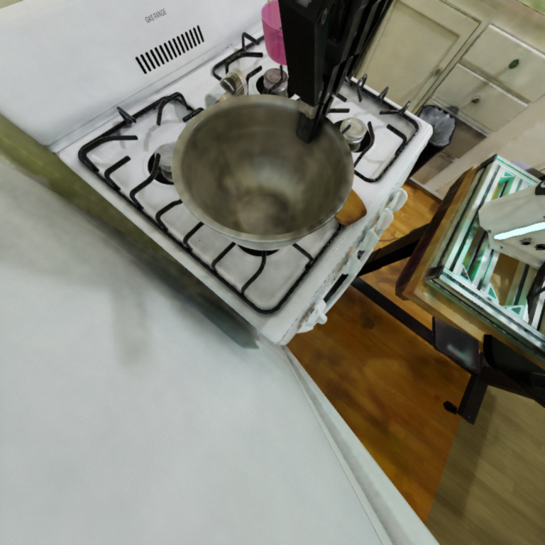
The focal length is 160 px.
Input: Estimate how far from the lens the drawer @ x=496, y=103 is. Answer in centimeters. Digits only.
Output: 93.9
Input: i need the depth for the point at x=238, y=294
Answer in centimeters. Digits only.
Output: 24.7
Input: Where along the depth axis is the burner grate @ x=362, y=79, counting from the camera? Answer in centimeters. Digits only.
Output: 35.4
